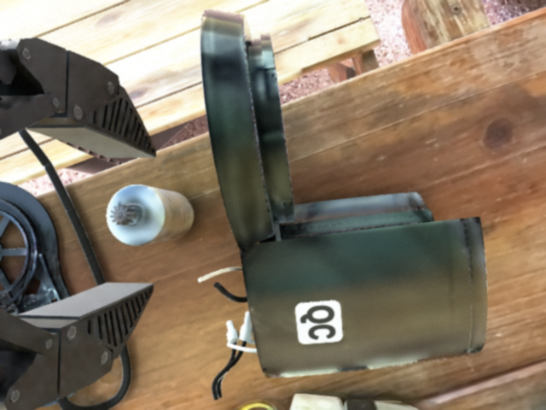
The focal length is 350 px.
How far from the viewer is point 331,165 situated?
10.12 inches

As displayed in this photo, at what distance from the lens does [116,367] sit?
0.263 meters

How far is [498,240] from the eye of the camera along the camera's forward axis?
0.247 metres

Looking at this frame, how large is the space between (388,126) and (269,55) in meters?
0.137

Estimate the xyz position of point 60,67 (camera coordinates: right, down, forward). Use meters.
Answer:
(-0.072, -0.047, 0.117)

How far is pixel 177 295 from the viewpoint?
26.1 cm

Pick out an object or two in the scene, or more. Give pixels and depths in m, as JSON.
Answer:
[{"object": "long black cord", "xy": [27, 138], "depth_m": 0.266}, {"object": "silver electric motor", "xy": [134, 215], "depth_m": 0.197}, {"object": "black appliance housing", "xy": [322, 254], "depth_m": 0.162}]

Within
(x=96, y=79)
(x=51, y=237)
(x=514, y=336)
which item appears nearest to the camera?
(x=96, y=79)

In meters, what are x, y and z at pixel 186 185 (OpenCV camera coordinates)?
(-0.066, -0.015, 0.264)

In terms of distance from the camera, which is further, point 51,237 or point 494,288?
point 51,237

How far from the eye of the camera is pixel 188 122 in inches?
36.74

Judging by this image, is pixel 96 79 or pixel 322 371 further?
pixel 322 371

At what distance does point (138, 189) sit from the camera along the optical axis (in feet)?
0.662

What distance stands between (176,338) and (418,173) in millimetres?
216

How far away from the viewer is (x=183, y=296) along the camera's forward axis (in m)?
0.261

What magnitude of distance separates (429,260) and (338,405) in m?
0.134

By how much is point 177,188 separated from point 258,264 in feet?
0.417

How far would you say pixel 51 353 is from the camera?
114 millimetres
